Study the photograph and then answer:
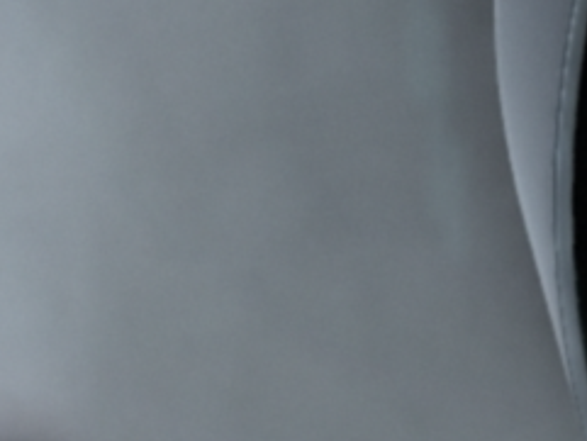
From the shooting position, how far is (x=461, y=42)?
30.8 centimetres

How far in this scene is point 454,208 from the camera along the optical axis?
320 millimetres

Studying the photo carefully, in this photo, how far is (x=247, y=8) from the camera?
0.306 meters

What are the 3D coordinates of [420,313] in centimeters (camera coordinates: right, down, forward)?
(2.1, 1.6, 32.8)

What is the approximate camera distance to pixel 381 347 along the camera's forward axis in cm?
33.0

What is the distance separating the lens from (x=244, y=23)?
30.7cm

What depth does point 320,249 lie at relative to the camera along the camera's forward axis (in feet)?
1.059

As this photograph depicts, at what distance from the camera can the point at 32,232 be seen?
321 mm

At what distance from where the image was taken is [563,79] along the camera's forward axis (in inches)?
7.74

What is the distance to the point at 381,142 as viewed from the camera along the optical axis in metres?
0.315
